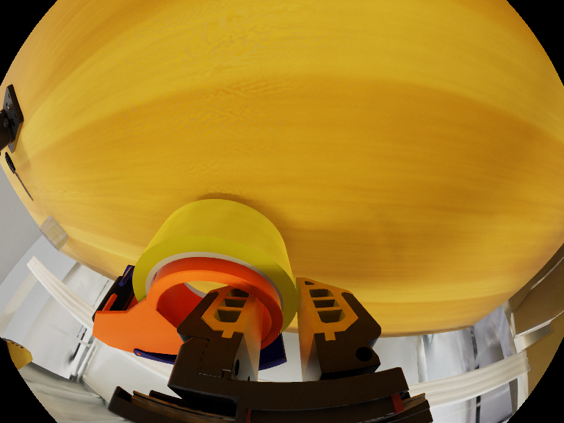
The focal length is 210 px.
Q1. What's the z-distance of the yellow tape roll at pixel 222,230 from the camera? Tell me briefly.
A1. Somewhere near 96 millimeters.

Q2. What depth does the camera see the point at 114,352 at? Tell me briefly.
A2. Looks like 630 millimeters.

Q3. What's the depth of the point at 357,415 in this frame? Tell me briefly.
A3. Close to 34 millimeters.

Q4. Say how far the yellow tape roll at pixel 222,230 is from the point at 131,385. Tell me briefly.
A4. Roughly 1048 millimeters in a straight line.

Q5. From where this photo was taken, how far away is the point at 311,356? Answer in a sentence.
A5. The camera is 67 millimeters from the point at 311,356.

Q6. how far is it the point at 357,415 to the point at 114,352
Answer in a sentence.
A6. It comes to 1185 millimeters.

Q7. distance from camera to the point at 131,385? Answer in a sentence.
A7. The depth is 519 millimeters.

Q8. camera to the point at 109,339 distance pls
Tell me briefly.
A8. Depth: 98 millimeters.

